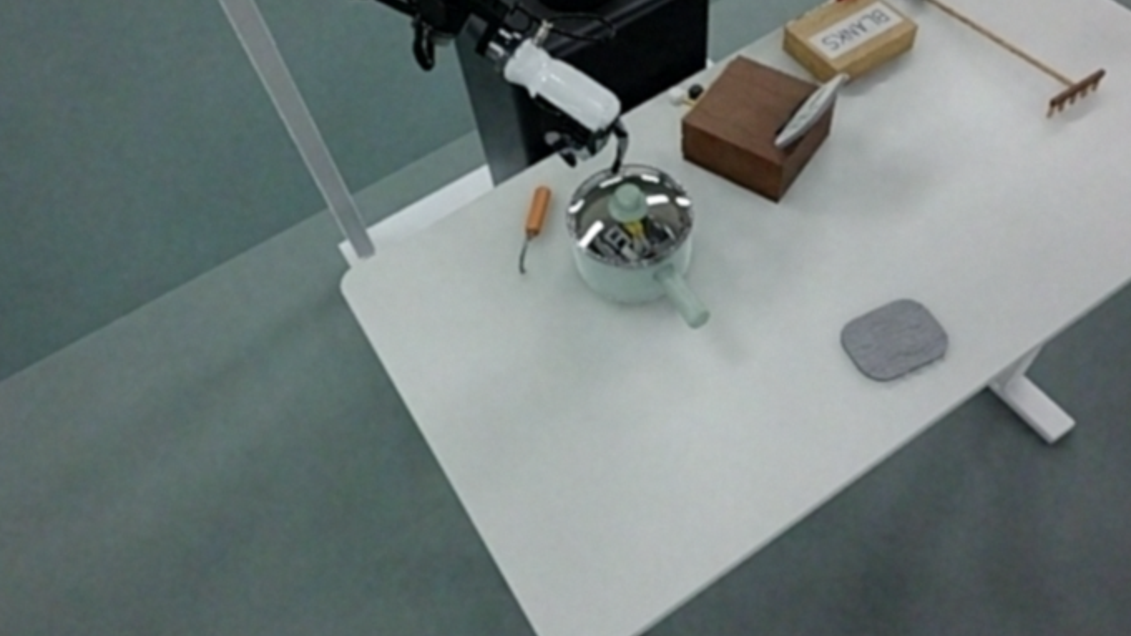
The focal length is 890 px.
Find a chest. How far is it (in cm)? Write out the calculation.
Pixel: (738, 107)
Opposite edges: (676, 88), (815, 153)
Span in the image = √((815 − 676)² + (153 − 88)²) = 153 px
True span ≈ 21.1 cm
Depth = focal length × true span ÷ span in the image = 890 × 21.1 ÷ 153 = 122.7 cm
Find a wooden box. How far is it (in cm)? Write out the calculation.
Pixel: (887, 34)
Opposite edges: (805, 67), (892, 6)
Span in the image = √((892 − 805)² + (67 − 6)²) = 106 px
True span ≈ 15.9 cm
Depth = focal length × true span ÷ span in the image = 890 × 15.9 ÷ 106 = 133.5 cm
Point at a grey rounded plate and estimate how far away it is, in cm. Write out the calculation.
Pixel: (864, 337)
Opposite edges: (850, 359), (936, 320)
Span in the image = √((936 − 850)² + (359 − 320)²) = 94 px
True span ≈ 11.8 cm
Depth = focal length × true span ÷ span in the image = 890 × 11.8 ÷ 94 = 111.7 cm
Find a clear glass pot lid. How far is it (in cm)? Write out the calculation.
Pixel: (641, 231)
Opposite edges: (567, 215), (692, 215)
Span in the image = 692 − 567 = 125 px
True span ≈ 15.4 cm
Depth = focal length × true span ÷ span in the image = 890 × 15.4 ÷ 125 = 109.6 cm
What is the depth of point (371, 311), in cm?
119.7
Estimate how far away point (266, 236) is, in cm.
240.2
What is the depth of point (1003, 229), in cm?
113.9
